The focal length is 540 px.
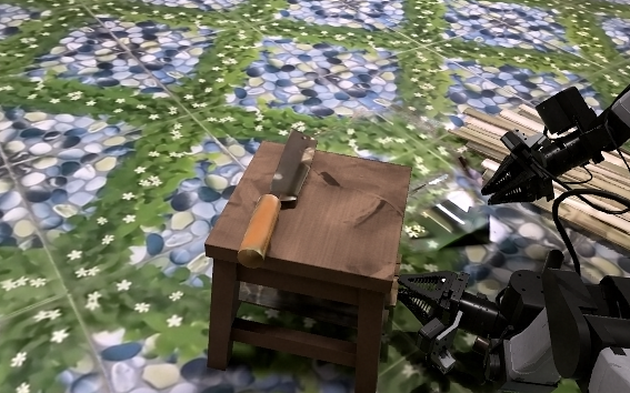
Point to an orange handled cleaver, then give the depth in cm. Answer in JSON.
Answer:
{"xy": [300, 150], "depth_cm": 83.8}

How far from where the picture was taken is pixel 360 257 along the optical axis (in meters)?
0.67

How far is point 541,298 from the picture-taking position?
0.72m

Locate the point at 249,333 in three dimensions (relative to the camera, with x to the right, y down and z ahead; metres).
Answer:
(-0.095, 0.200, 0.783)

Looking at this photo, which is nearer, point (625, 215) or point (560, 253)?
point (560, 253)

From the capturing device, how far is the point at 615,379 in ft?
1.46

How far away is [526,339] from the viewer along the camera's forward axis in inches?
26.48

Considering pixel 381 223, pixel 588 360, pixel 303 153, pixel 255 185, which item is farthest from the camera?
pixel 303 153

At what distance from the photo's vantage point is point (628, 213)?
113.7 cm

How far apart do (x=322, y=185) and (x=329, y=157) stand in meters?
0.07

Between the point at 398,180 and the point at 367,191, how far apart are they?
5.7 cm

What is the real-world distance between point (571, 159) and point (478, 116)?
1.714 feet

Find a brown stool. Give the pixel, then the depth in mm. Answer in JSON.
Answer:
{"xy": [351, 263], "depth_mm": 665}

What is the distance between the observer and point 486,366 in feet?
2.46

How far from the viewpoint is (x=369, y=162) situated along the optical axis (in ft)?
2.72

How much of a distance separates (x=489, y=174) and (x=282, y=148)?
58.6 cm

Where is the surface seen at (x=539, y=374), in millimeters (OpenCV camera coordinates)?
(283, 225, 671)

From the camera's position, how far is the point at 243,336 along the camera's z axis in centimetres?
79.0

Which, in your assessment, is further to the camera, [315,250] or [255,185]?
[255,185]
